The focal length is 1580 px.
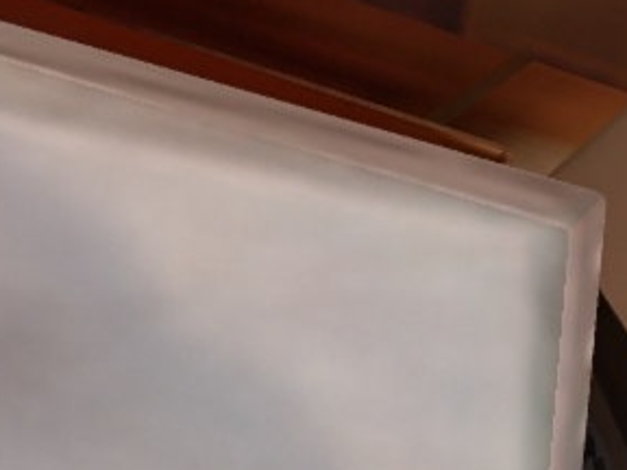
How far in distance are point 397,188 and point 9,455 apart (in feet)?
0.194

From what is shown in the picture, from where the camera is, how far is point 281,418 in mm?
143

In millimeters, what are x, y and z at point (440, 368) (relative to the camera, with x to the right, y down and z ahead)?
(10, 11, 132)

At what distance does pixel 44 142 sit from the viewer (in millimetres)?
145

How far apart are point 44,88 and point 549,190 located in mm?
47

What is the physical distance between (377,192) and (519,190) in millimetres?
11

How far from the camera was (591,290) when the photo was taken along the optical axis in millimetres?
129

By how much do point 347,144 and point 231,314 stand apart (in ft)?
0.066

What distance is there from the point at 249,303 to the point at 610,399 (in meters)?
0.038

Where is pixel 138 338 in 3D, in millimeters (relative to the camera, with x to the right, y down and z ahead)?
(-16, 10, 148)

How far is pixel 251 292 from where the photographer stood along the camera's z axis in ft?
0.457

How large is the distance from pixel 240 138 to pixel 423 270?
0.019 meters

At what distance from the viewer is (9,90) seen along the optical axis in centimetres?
14.5

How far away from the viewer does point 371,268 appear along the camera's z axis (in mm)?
132

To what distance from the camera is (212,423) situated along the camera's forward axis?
147 mm

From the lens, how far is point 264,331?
0.140 metres

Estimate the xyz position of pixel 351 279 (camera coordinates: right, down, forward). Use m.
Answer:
(0.003, 0.004, 0.133)

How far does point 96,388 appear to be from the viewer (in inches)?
6.04
